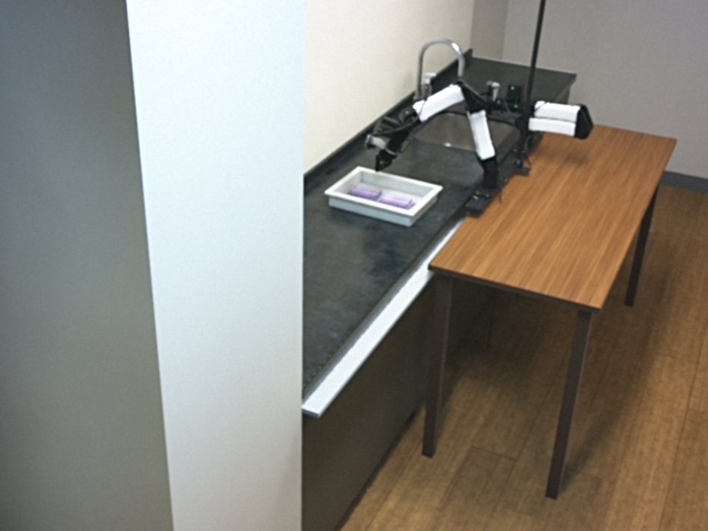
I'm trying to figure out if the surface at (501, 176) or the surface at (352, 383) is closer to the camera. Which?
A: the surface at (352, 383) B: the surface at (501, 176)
A: the surface at (352, 383)

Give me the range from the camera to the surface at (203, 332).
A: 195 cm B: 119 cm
A: 195 cm

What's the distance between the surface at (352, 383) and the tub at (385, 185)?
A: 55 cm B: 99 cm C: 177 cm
B: 99 cm

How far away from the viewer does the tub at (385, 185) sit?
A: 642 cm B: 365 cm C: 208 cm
B: 365 cm

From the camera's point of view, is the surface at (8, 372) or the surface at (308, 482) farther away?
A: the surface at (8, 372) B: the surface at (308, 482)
B: the surface at (308, 482)

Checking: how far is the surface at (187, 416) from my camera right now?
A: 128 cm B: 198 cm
B: 198 cm

